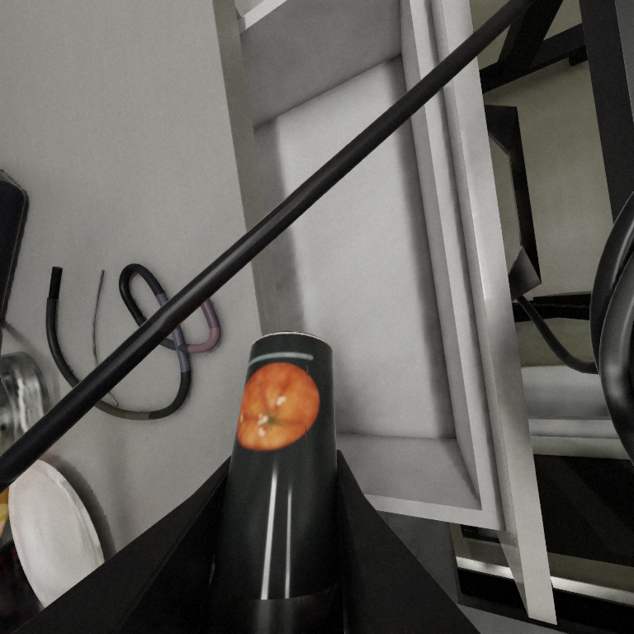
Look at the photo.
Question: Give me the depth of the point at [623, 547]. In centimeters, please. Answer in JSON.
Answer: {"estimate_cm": 26.0}

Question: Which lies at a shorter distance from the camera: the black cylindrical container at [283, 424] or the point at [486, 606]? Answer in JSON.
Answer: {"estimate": "black cylindrical container at [283, 424]"}

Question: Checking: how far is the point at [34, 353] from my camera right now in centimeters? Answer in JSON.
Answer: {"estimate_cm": 34.9}

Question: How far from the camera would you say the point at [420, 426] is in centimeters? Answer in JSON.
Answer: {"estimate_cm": 34.1}

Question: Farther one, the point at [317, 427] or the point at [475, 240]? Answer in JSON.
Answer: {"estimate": "point at [475, 240]"}

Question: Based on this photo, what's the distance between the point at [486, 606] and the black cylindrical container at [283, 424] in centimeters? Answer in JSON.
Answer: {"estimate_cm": 40.2}

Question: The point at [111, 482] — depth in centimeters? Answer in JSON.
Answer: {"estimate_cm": 29.7}

